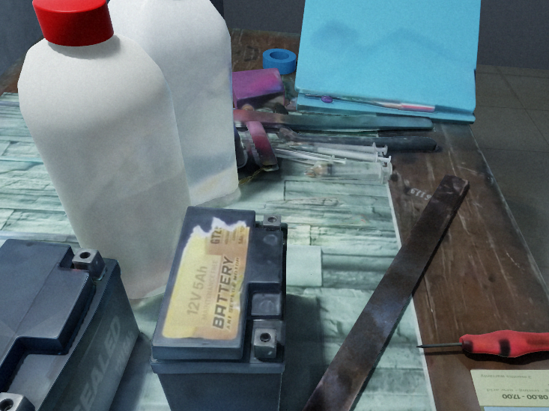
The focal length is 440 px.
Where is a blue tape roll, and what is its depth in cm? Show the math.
Location: (283, 57)
Opposite edges: (263, 61), (295, 61)
Size in the image = 295 - 263 = 32 px
Real size ≈ 4.7 cm
Depth = focal length × real size / size in the image = 440 × 4.7 / 32 = 64.6 cm
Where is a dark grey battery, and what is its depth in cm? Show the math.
Location: (228, 271)
Opposite edges: (159, 313), (285, 321)
Size in the image = √((285 - 159)² + (321 - 313)²) = 126 px
Real size ≈ 6.8 cm
Depth = focal length × real size / size in the image = 440 × 6.8 / 126 = 23.7 cm
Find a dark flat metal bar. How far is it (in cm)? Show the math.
Location: (386, 305)
Opposite edges: (369, 298), (399, 315)
Size in the image = √((399 - 369)² + (315 - 298)²) = 34 px
Real size ≈ 2.8 cm
Depth = focal length × real size / size in the image = 440 × 2.8 / 34 = 36.2 cm
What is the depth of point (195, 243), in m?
0.269
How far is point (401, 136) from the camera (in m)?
0.528
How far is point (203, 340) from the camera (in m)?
0.224
